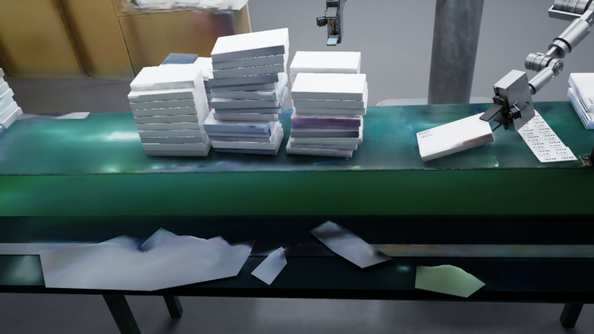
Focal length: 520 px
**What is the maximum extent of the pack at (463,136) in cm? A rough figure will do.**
20 centimeters

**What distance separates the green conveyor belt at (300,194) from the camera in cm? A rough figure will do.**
141 centimeters

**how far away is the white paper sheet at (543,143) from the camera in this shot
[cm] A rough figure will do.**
149 centimeters

